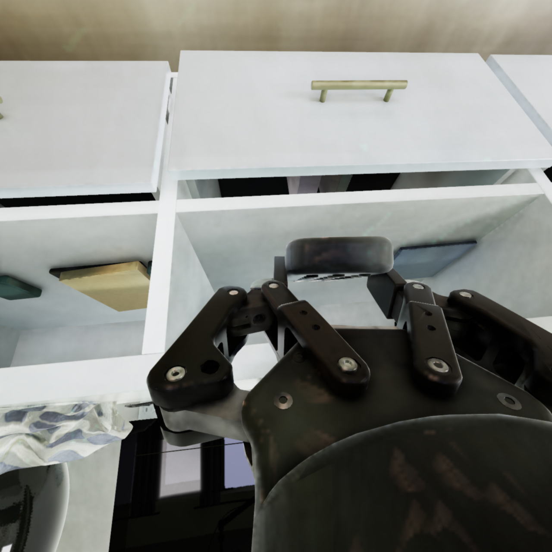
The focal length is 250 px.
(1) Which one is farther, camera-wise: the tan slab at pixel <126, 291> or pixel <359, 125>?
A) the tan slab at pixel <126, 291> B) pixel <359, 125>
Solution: A) the tan slab at pixel <126, 291>
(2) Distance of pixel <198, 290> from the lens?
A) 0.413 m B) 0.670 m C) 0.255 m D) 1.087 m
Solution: A) 0.413 m
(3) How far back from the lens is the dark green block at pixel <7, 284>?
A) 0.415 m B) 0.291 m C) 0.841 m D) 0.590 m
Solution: A) 0.415 m
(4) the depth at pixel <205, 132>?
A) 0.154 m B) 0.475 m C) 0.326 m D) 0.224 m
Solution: C) 0.326 m
